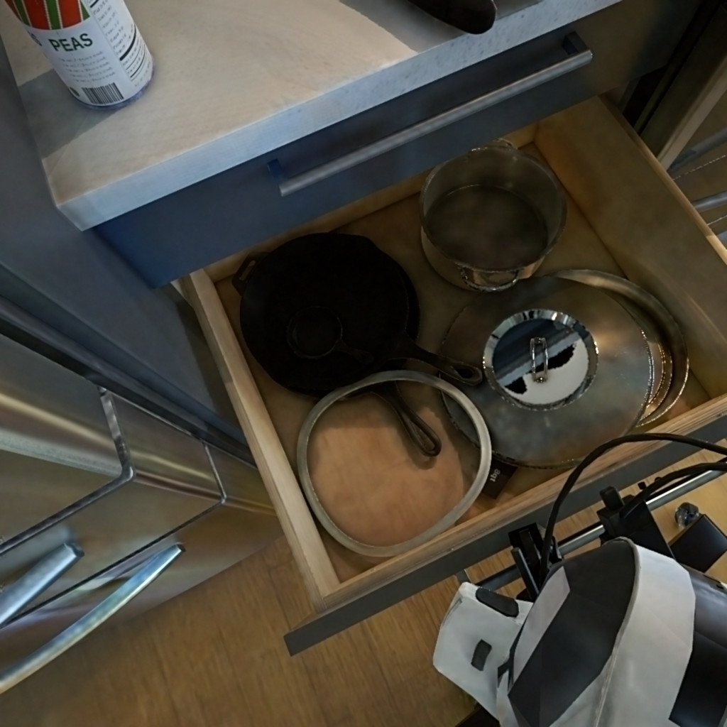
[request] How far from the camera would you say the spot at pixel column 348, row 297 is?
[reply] 88.8 centimeters.
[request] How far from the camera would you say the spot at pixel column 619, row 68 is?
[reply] 64.1 centimeters.
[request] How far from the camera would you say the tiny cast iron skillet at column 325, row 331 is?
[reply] 86.9 centimeters.
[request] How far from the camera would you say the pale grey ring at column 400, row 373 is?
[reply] 82.1 centimeters.
